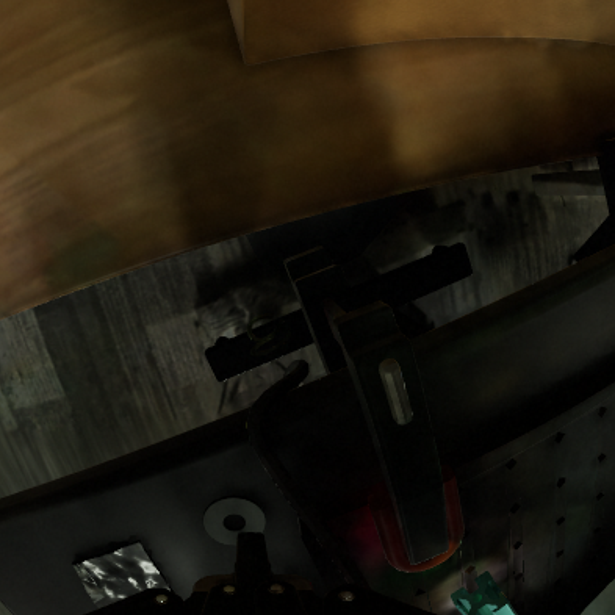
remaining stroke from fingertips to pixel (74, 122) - 5 cm
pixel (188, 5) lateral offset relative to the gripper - 3 cm left
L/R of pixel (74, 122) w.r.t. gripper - left
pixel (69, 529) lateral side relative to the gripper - left
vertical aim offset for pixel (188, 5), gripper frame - 25 cm up
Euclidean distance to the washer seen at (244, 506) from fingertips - 2 cm
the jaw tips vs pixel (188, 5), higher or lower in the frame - lower
